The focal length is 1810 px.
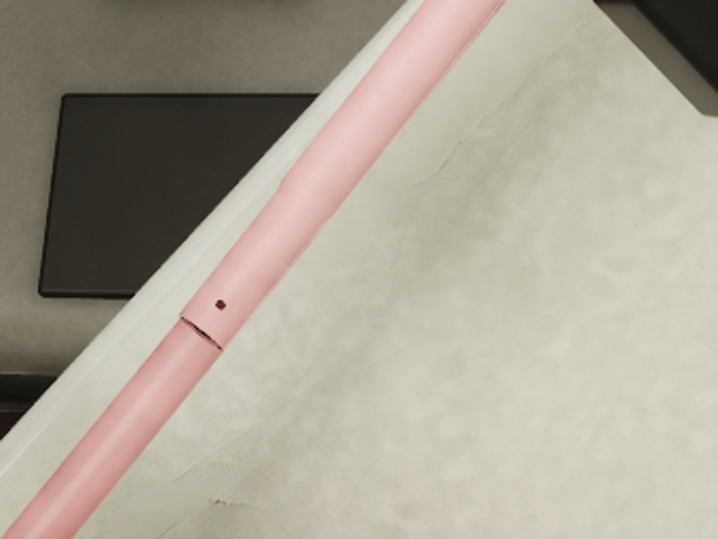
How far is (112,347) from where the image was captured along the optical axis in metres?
0.669

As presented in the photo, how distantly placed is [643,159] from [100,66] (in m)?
0.666

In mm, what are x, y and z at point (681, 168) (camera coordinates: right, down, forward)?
(118, -37, 671)

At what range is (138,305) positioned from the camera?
67.4cm

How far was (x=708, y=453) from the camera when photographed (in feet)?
2.084

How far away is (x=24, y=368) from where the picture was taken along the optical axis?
124.0 centimetres

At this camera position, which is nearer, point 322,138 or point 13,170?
point 322,138

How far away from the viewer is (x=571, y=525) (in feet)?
2.073

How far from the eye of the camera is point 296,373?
0.660 m

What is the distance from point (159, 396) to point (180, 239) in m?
0.677

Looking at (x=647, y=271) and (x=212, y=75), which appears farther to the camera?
(x=212, y=75)

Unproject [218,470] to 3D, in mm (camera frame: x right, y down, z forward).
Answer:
(-50, 72, 651)

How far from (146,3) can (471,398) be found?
0.697m

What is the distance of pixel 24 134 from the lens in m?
1.253

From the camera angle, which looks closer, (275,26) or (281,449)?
(281,449)

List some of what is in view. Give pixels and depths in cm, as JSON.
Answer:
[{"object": "pink rod", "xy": [222, 316], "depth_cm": 46.4}]

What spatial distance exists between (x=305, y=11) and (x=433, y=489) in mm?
676

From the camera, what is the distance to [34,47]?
1.275 metres
